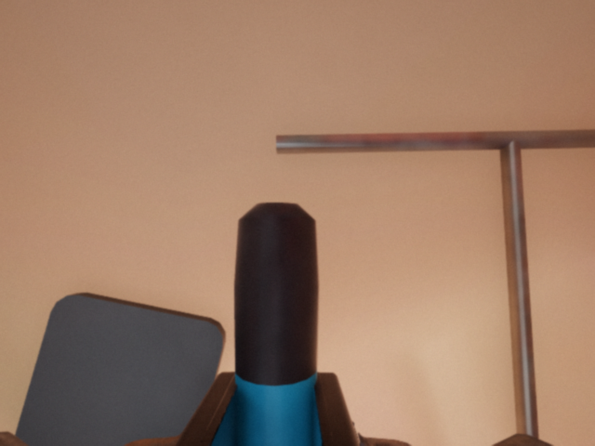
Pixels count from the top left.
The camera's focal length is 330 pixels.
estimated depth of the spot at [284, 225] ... 72 mm.
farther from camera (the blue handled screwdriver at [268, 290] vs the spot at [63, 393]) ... The spot at [63, 393].
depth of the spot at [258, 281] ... 71 mm.
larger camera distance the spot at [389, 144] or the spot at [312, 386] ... The spot at [389, 144].
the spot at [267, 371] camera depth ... 71 mm.
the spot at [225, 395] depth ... 70 mm.
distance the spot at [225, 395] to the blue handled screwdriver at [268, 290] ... 24 mm.
